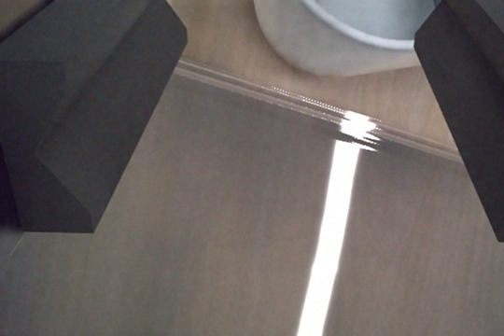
How far forward until the jaws are level with the spot at <269, 51>? Answer in a sentence. -> In the gripper's forward direction, the gap from the tips to the spot at <269, 51> measures 11.4 cm.
In end-effector terms, how much left/right and up/down until the tool tip points at the spot at <392, 108>? Answer in a sentence. -> To aim the arm at the spot at <392, 108>, jog it 3.6 cm to the right and 7.6 cm down.
Right or left: which way to slide the gripper toward the spot at <269, 51>? Answer in a sentence. -> The side of the gripper that the spot at <269, 51> is on is the left.
